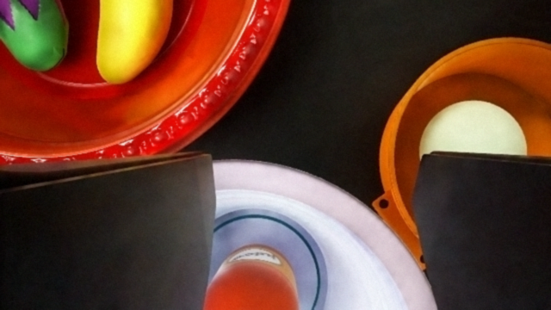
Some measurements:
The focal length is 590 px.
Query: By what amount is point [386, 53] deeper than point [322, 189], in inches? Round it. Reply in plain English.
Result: Subtracting the depth of point [322, 189] from that of point [386, 53] gives 5 inches.
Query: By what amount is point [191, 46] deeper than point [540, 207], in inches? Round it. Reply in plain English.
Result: Subtracting the depth of point [540, 207] from that of point [191, 46] gives 8 inches.
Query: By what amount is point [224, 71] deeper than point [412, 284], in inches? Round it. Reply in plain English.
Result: Subtracting the depth of point [412, 284] from that of point [224, 71] gives 3 inches.
